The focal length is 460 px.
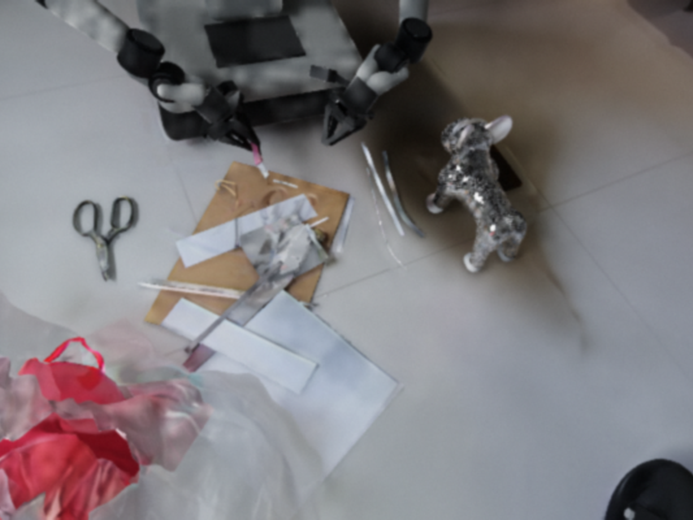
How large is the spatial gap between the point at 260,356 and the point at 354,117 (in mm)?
480

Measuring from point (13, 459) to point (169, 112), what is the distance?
29.03 inches

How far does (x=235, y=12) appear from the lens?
1.046m

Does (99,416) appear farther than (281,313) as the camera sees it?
No

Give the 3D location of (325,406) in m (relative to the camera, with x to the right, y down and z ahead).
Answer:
(-0.037, 0.266, 0.838)

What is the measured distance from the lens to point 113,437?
2.353 feet

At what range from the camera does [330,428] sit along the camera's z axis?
0.819 m

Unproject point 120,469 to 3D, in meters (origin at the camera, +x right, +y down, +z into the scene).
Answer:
(-0.315, 0.293, 0.659)

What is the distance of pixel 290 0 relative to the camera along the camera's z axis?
115.4 cm

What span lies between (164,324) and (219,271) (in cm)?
14.6

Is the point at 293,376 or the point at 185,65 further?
the point at 185,65

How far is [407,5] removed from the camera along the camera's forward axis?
88.6 centimetres

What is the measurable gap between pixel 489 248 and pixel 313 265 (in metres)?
0.366

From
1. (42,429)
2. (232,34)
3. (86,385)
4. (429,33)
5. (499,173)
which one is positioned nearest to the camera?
(42,429)

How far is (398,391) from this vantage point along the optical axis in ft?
2.812

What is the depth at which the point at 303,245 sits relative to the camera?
98.6cm

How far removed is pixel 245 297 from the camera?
928 mm

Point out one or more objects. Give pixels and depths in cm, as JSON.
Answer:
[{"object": "brown cardboard sheet", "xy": [256, 194], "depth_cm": 106.9}, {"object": "grey scissors", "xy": [107, 242], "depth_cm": 97.5}, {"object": "white paper sheet", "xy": [336, 394], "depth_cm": 84.9}]
